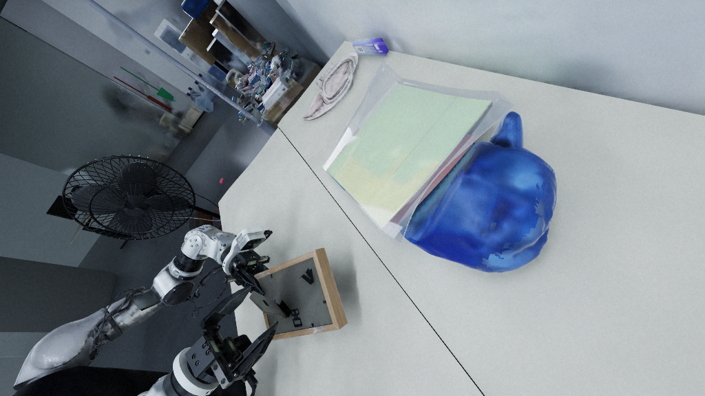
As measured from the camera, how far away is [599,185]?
30.1cm

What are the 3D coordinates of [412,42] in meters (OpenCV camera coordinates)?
(0.147, -0.386, 0.603)

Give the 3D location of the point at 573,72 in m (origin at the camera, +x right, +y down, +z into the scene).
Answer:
(0.324, -0.184, 0.358)

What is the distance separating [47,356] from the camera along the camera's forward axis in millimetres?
417

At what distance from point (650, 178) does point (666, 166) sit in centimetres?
1.9

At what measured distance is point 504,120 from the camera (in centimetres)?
30.9

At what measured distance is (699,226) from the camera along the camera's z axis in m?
0.243

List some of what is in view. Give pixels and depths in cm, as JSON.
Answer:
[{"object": "pale green packet", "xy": [409, 140], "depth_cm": 44.4}]

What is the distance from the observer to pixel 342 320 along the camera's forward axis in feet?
1.197

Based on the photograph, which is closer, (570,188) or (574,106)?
(570,188)

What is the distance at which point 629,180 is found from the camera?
0.939 feet

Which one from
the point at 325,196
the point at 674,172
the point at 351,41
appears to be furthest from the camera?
the point at 351,41

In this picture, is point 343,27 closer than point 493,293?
No

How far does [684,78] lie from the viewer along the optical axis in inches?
10.57

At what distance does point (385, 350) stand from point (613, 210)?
1.137 feet

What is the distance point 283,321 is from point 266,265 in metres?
0.245

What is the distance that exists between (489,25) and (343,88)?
16.86 inches

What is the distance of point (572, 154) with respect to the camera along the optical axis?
0.331 meters
